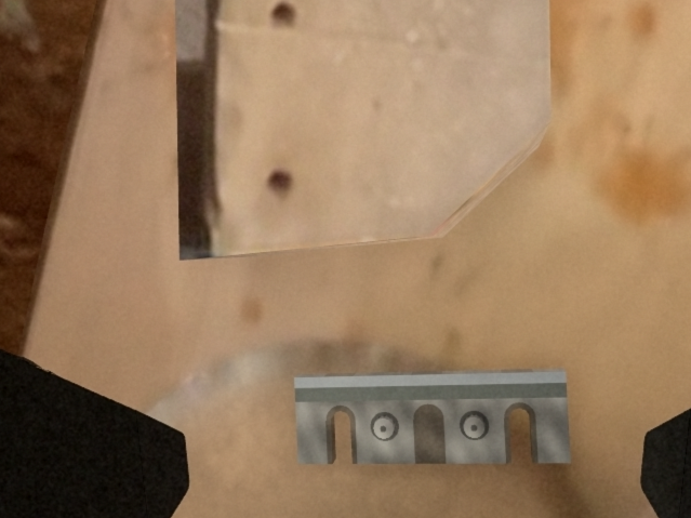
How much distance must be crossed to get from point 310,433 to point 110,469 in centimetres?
9.4

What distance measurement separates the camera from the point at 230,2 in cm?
13.7

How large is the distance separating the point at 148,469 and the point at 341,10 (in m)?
0.109

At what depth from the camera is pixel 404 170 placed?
0.126 meters

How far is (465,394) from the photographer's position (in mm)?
157

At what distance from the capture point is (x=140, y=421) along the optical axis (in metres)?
0.089

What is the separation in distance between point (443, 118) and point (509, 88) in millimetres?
18

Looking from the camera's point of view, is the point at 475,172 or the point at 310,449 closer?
the point at 475,172

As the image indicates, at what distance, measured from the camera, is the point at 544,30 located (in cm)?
11.6

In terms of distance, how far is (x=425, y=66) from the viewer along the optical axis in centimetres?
12.4

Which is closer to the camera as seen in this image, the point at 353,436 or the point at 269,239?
the point at 269,239

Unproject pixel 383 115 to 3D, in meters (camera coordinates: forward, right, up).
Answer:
(0.127, 0.010, 0.037)

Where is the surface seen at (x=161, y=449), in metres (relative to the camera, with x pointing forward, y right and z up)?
(0.096, -0.030, -0.032)

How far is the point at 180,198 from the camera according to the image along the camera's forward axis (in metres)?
0.142

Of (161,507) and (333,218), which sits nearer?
(161,507)

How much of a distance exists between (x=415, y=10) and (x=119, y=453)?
0.367 feet

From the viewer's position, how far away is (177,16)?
14.1cm
